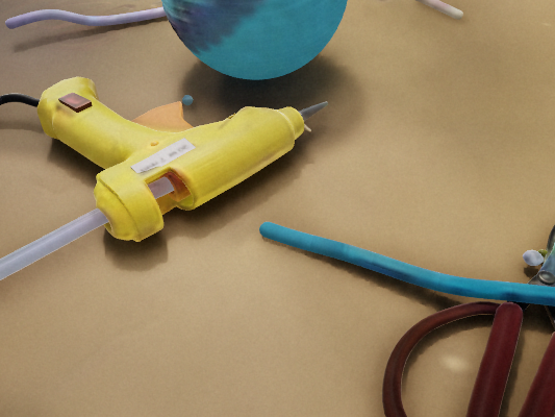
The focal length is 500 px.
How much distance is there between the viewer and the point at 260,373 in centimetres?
17.0

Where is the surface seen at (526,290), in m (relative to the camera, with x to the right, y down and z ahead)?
(0.089, 0.029, 0.181)

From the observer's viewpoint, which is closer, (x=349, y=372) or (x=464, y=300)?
(x=349, y=372)

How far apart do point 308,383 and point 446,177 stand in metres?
0.13

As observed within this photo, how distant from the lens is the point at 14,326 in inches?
7.12

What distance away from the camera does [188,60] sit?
0.32 meters

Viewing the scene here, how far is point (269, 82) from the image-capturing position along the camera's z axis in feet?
0.99

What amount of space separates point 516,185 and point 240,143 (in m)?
0.13

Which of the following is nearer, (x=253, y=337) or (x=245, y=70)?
(x=253, y=337)

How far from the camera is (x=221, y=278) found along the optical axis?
19.8cm

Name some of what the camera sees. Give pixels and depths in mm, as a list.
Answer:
- yellow hot glue gun (255, 146): 223 mm
- red handled scissors (504, 353): 166 mm
- whitish pipe cleaner (437, 6): 374 mm
- long lavender pipe cleaner (122, 18): 348 mm

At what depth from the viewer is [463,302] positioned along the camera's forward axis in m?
0.19

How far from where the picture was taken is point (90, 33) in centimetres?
34.4

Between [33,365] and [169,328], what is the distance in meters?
0.05

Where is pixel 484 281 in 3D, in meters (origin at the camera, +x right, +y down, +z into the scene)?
(0.075, 0.027, 0.184)

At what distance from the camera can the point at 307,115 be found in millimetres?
251

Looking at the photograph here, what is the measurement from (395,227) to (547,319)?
2.61 inches

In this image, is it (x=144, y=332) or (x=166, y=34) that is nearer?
(x=144, y=332)
